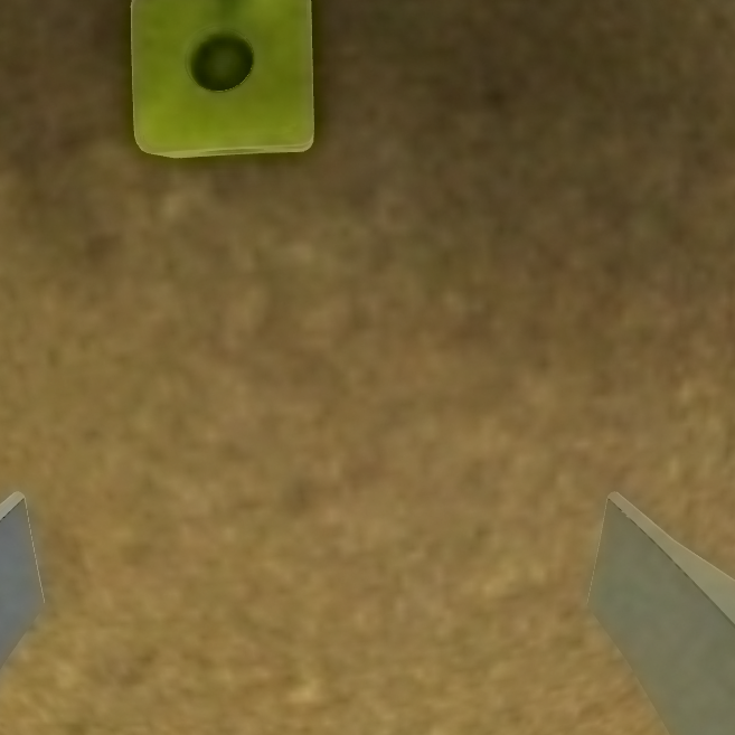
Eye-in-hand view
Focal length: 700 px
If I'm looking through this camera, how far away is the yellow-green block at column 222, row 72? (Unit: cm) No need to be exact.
12 cm

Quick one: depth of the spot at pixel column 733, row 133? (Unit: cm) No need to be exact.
16 cm

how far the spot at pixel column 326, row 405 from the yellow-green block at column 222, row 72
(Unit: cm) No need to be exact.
8 cm

